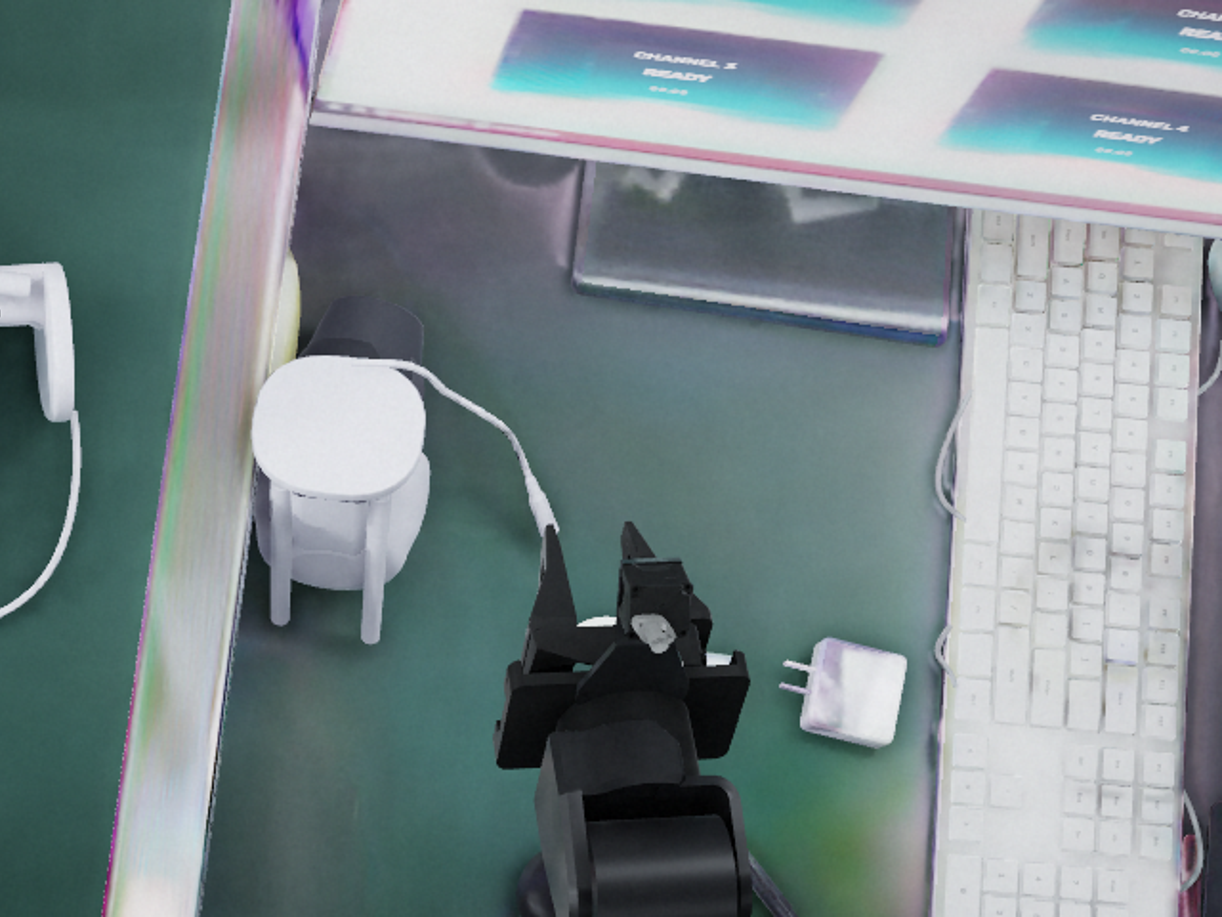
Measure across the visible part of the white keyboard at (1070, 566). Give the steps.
Real span ≈ 12.9 cm
Edge pixels: (947, 562), (1191, 571)
Span in pixels = √((1191 − 947)² + (571 − 562)²) = 244 px
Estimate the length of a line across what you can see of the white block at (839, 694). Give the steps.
Real span ≈ 4.9 cm
Edge pixels: (829, 737), (852, 644)
Span in pixels = √((852 − 829)² + (737 − 644)²) = 96 px
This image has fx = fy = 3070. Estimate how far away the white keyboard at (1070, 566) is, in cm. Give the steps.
Depth = focal length × real span / span in pixels = 3070 × 12.9 / 244 = 162.3 cm
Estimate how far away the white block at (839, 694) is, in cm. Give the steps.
Depth = focal length × real span / span in pixels = 3070 × 4.9 / 96 = 156.7 cm
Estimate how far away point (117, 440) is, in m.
1.434
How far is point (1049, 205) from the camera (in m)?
1.557
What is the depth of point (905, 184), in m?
1.544
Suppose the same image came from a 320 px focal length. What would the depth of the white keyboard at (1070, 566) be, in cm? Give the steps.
Depth = focal length × real span / span in pixels = 320 × 12.9 / 244 = 16.9 cm
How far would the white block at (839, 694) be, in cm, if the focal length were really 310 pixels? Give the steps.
Depth = focal length × real span / span in pixels = 310 × 4.9 / 96 = 15.8 cm
